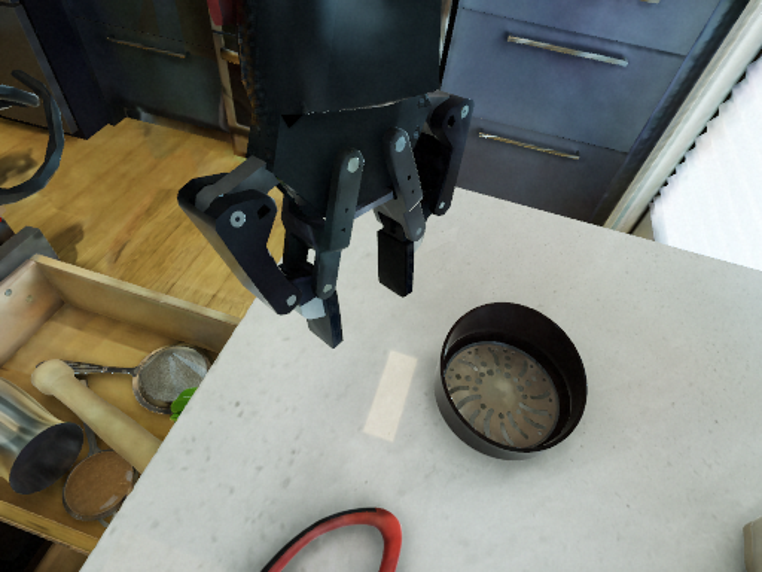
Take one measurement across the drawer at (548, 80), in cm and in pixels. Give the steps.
True span ≈ 63.6 cm
Endpoints: (446, 59), (656, 104)
Apparent span = √((656 − 446)² + (104 − 59)²) = 215 px
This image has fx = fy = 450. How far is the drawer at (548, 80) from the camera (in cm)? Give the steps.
Distance = focal length × true span ÷ apparent span = 450 × 63.6 ÷ 215 = 133.1 cm
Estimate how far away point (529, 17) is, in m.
1.25
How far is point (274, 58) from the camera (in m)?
0.14
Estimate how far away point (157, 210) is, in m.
1.64
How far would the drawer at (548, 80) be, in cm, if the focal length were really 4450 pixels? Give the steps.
Distance = focal length × true span ÷ apparent span = 4450 × 63.6 ÷ 215 = 1316.4 cm
